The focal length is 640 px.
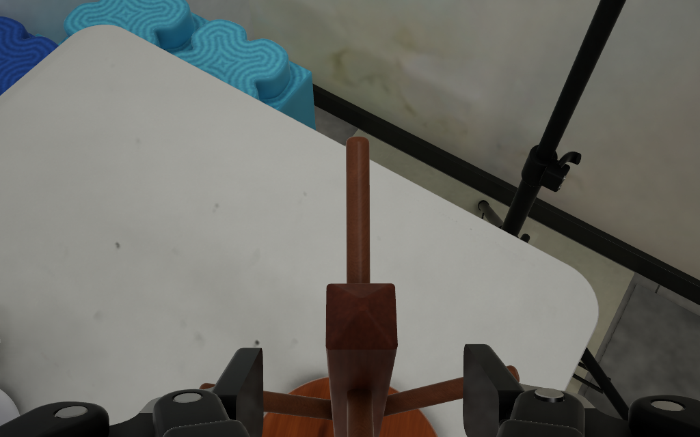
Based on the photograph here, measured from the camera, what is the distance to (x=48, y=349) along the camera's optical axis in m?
0.52

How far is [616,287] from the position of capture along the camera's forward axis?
1.16 m

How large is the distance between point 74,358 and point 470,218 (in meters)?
0.35

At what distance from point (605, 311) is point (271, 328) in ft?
2.63

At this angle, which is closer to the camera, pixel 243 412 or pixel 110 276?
pixel 243 412

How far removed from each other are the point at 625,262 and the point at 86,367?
0.97 m

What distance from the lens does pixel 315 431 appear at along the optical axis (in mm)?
466

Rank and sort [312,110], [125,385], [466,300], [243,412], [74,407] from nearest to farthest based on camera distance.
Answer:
[74,407]
[243,412]
[125,385]
[466,300]
[312,110]

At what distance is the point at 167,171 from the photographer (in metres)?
0.60

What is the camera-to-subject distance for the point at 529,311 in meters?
0.53

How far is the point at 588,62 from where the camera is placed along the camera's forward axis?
55.8cm

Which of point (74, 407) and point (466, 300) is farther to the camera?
point (466, 300)

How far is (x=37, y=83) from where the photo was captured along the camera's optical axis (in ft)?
2.14

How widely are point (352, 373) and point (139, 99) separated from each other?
0.51m

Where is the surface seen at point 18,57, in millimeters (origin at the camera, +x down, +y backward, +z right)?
(-183, -726, -376)

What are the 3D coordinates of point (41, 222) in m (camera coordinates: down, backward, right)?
(0.004, -0.572, -0.276)

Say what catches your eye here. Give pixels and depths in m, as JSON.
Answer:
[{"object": "stand", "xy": [599, 31], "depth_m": 0.528}]

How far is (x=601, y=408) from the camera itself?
104.8 cm
